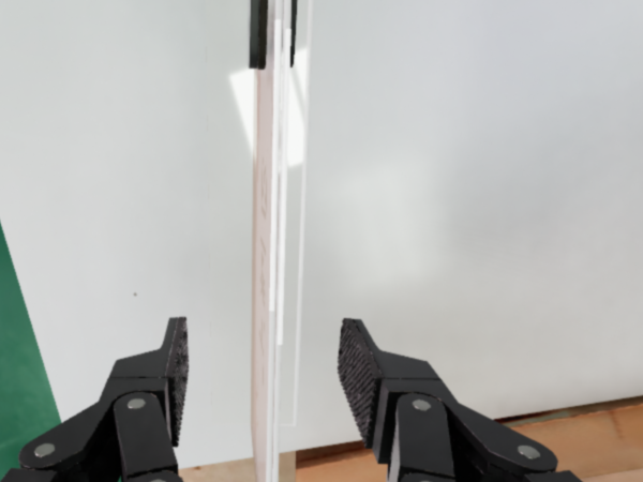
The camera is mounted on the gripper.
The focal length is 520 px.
[INFO] Euclidean distance the spot at pixel [404, 12] to the spot at pixel [480, 122] (m): 0.10
[INFO] true distance the spot at pixel [77, 280] to the spot at pixel [340, 127] (m): 0.25
[INFO] camera proximity the spot at pixel [77, 280] vs the spot at pixel [16, 297]: spot at pixel [77, 280]
